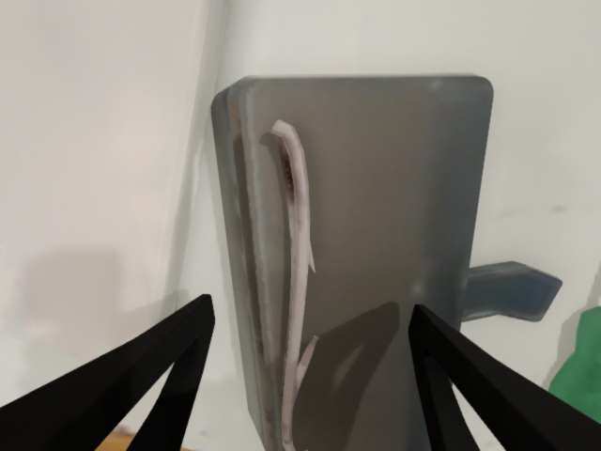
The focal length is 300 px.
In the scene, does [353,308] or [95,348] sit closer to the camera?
[353,308]

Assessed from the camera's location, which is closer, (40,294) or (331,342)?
(331,342)

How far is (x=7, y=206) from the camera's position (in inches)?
5.01

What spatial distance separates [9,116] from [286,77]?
112mm

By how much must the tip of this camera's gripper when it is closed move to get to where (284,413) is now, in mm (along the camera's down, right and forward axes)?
(44, -10, 12)

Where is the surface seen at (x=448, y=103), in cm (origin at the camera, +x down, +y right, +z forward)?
(-3.8, 4.6, 9.3)

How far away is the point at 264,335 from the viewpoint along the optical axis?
11.5cm

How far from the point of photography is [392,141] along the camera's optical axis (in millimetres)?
96

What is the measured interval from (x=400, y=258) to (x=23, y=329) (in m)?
0.177

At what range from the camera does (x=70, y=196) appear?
0.403 feet

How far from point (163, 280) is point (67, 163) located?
6.0 cm

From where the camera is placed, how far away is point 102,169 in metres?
0.118

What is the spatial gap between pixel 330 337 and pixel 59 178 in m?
0.126

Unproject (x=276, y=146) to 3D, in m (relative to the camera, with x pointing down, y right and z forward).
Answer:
(-0.025, -0.008, 0.095)

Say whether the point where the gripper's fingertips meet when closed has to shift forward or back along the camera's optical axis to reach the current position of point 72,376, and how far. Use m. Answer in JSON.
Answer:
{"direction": "back", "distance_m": 0.049}

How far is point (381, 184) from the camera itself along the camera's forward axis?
10.0 cm

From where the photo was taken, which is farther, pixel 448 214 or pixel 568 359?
pixel 568 359

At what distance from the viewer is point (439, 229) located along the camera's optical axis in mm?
105

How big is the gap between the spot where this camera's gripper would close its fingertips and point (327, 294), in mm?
9

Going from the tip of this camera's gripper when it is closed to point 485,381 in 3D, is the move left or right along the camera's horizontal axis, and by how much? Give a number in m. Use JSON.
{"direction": "right", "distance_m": 0.035}

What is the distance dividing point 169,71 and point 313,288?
93 mm

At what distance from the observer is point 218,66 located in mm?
116

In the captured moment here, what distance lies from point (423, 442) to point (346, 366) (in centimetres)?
5.6

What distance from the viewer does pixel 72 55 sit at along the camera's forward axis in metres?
0.108

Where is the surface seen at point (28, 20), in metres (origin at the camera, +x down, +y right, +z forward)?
(-0.072, -0.096, 0.106)
